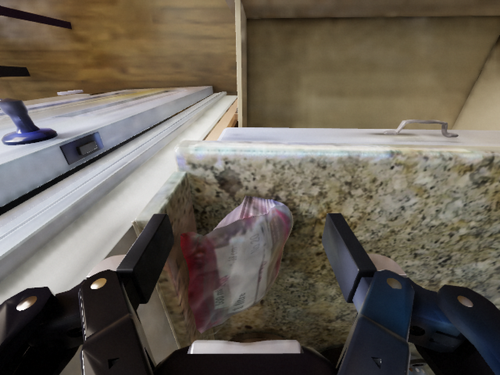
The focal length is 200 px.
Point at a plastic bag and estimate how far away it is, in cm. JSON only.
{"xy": [230, 278], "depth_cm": 24.8}
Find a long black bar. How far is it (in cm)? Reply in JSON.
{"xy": [7, 13], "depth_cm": 69.9}
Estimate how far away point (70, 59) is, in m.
1.004
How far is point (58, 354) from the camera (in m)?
0.069
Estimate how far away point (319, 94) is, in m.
0.587
